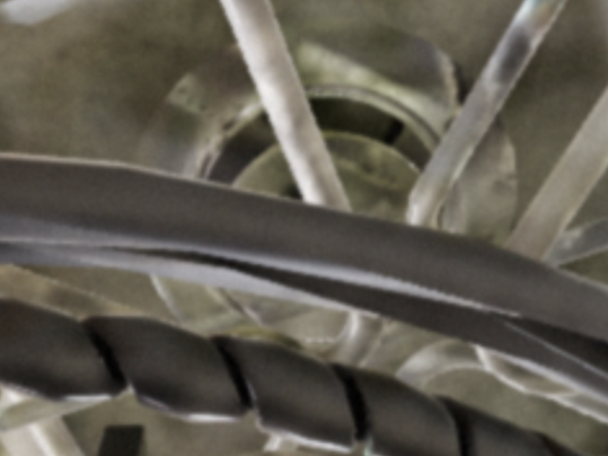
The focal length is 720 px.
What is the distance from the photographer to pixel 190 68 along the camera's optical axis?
19.4 centimetres

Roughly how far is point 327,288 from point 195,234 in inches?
0.53

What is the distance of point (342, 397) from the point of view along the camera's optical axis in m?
0.089

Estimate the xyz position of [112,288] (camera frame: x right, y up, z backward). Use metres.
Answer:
(-0.060, -0.019, -0.223)

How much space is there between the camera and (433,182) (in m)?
0.160

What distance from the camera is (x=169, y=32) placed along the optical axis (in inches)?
7.45

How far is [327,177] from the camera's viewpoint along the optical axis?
0.118m

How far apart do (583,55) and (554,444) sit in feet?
0.436

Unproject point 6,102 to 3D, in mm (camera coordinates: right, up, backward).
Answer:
(-84, 35, -194)

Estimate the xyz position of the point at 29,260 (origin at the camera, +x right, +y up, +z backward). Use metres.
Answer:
(-0.019, -0.002, -0.048)

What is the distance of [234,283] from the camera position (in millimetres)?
55

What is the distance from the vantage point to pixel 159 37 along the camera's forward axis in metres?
0.190

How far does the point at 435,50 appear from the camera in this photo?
0.199m

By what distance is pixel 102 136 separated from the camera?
20.1 centimetres
